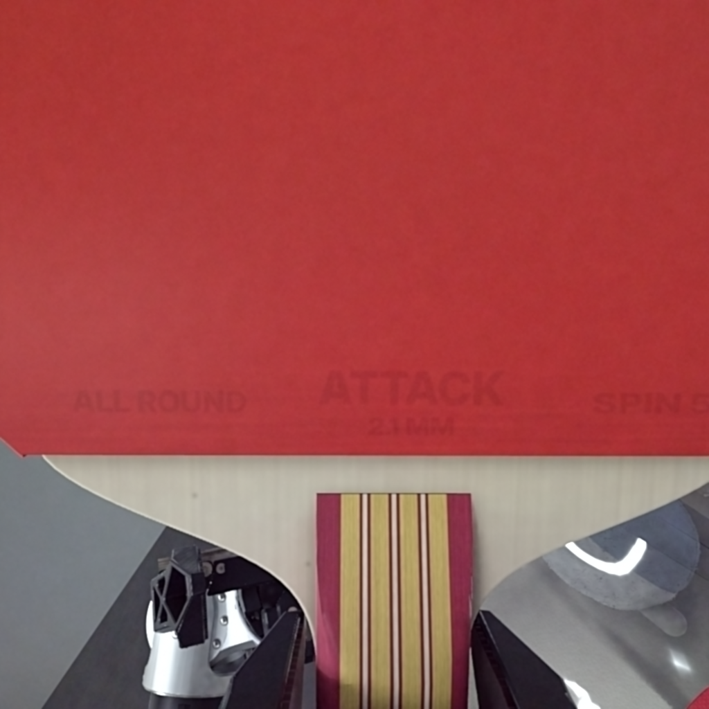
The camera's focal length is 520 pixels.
**Question:** What's the camera's distance to the surface at (706, 216)?
**Answer:** about 7.0 cm

**Question:** What distance is there between the surface at (440, 542) and the surface at (424, 671)?
**Answer:** about 1.7 cm

**Question:** what depth is the surface at (424, 671) at
**Answer:** about 7.3 cm

